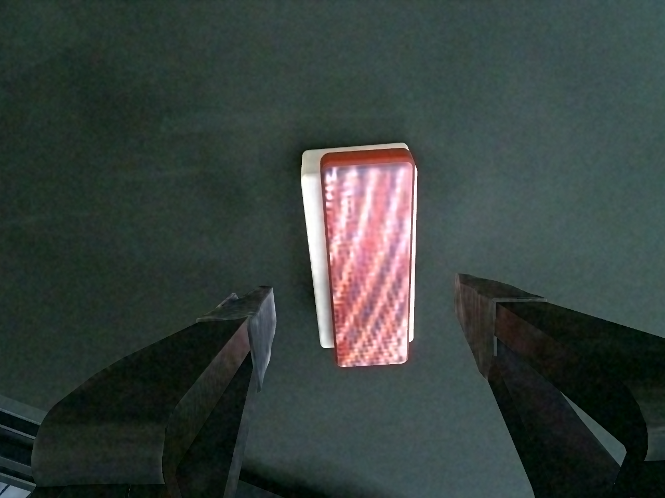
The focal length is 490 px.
the red white block near x=349, y=255 distance from viewpoint: 14.4 cm.
the point at x=632, y=209 depth: 17.3 cm.
depth of the point at x=567, y=123: 15.5 cm.
sensor-to-point at x=190, y=114 distance: 15.0 cm.
estimated depth of the point at x=202, y=486: 10.0 cm.
farther one between the point at x=508, y=140 and the point at x=557, y=468: The point at x=508, y=140.
the red white block near x=349, y=255 to the point at x=190, y=114 dist: 6.6 cm.
